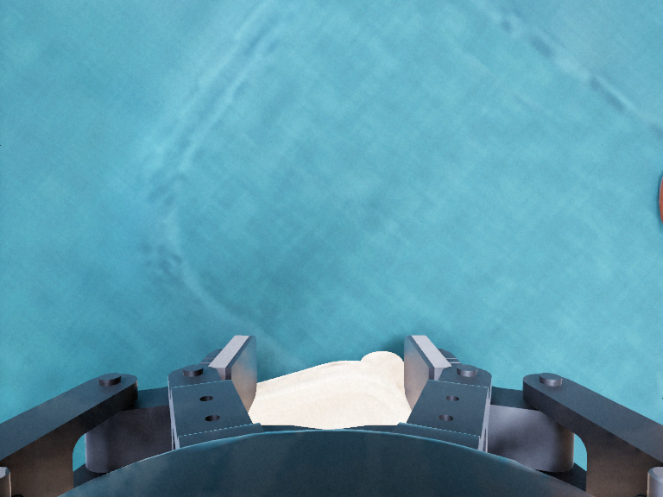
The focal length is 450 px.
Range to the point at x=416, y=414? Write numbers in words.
Eight centimetres.
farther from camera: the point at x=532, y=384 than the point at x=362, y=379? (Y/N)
N.
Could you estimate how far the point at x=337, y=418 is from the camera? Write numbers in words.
Sixteen centimetres.
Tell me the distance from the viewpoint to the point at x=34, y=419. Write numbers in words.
Nine centimetres.
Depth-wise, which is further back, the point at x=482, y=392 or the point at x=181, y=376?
The point at x=181, y=376.
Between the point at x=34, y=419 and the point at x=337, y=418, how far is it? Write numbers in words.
Ten centimetres.
